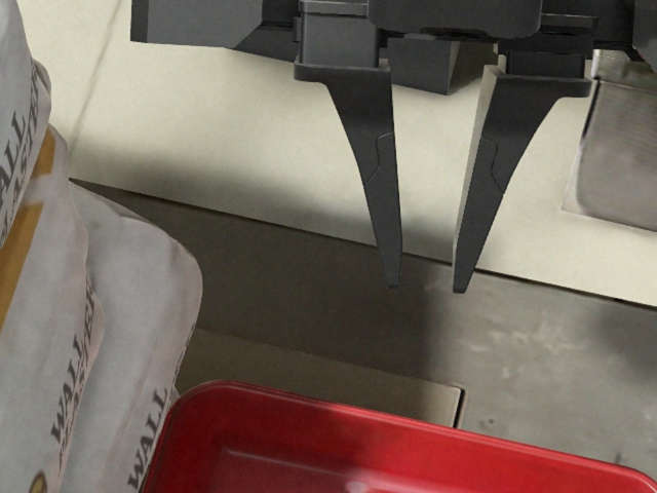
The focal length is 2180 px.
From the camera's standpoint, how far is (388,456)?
3.359 feet

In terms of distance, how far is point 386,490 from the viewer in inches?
40.73

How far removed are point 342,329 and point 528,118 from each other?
537 millimetres

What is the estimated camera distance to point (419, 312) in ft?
3.89

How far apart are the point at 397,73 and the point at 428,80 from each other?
0.75 inches

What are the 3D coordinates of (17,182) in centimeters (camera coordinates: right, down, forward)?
(-10.5, -2.2, 73.4)

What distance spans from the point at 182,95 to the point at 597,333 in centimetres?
31.1

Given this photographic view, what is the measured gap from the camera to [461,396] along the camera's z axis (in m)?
1.17

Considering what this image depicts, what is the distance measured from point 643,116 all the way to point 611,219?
12.8cm

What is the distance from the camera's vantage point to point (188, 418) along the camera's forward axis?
101.5 centimetres

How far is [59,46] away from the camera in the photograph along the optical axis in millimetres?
1342

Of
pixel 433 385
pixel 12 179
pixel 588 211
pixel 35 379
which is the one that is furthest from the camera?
pixel 588 211

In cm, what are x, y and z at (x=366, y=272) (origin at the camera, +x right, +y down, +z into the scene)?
(2.1, 1.4, 119.5)

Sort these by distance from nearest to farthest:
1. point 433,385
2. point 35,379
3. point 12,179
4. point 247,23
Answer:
point 247,23 < point 12,179 < point 35,379 < point 433,385

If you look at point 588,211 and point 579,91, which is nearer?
point 579,91

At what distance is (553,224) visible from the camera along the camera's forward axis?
129.0cm

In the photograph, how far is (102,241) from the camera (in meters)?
0.93

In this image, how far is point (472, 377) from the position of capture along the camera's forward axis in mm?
1170

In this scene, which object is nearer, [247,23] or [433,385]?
[247,23]

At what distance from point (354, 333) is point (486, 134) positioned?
0.53 metres

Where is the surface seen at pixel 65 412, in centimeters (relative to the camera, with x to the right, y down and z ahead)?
(-10.1, 6.3, 83.1)

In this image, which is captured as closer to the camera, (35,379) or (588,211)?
(35,379)

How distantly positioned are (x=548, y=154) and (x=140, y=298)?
0.45 meters
